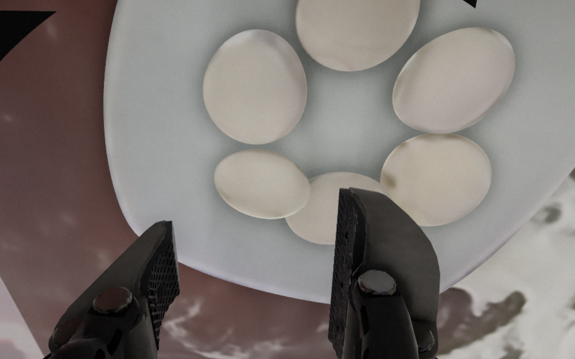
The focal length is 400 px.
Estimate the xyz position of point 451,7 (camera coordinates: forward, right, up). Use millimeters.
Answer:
(140, 58, 60)

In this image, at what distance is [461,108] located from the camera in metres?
0.150

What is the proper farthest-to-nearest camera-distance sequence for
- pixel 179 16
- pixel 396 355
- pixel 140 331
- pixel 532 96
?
pixel 532 96 > pixel 179 16 > pixel 140 331 > pixel 396 355

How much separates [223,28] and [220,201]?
77 mm

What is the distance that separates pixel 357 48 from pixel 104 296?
0.108 m

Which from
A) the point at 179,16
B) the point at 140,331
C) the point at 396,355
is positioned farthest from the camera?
the point at 179,16

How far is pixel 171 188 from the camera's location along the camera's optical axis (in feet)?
0.566

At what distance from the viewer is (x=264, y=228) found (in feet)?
0.629

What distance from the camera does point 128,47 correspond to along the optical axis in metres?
0.135

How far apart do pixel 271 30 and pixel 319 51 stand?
0.020 metres

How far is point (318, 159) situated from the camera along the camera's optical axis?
17.4 cm

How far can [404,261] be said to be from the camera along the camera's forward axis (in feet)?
0.299

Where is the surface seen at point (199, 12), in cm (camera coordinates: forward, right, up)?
(13.5, -3.0, 5.7)

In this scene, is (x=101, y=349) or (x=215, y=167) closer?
(x=101, y=349)

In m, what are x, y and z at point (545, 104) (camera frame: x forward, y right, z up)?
(0.156, 0.101, 0.029)

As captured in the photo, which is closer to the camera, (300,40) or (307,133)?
(300,40)

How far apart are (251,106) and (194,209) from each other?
0.060 metres

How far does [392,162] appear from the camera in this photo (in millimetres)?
166

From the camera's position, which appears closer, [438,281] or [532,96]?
[438,281]

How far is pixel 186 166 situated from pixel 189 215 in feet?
0.080

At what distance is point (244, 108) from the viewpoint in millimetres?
148

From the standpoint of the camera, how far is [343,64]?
14.0cm
